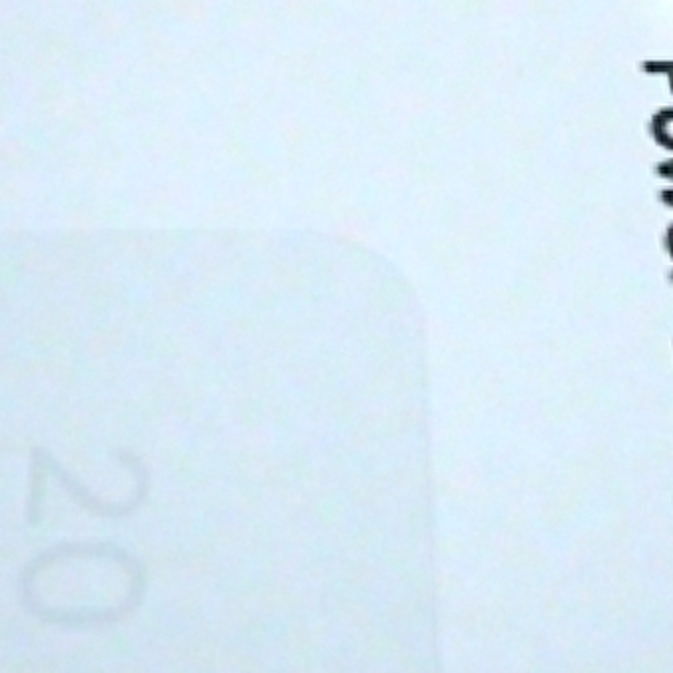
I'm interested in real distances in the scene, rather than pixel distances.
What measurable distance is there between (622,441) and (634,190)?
16mm

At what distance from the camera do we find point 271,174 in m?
0.082

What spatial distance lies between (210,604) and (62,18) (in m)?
0.040

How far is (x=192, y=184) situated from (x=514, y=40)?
23 mm

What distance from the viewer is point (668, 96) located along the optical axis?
0.085 meters

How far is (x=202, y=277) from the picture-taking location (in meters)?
0.079

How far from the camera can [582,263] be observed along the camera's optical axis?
0.081 m

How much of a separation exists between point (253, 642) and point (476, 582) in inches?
0.49

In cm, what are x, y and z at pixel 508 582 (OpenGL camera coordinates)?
(0.9, -1.3, -7.3)

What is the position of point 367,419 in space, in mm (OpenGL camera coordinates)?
(2, -5, -76)

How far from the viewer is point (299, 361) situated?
0.077 metres

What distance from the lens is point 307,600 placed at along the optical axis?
2.83 inches

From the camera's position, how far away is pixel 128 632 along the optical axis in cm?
7.1

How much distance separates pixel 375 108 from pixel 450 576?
0.030m

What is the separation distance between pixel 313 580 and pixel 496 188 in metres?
0.027

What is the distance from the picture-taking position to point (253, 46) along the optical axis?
0.283ft

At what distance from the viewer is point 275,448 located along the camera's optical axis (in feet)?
0.247

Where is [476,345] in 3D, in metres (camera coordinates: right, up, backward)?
(0.008, -0.001, -0.078)
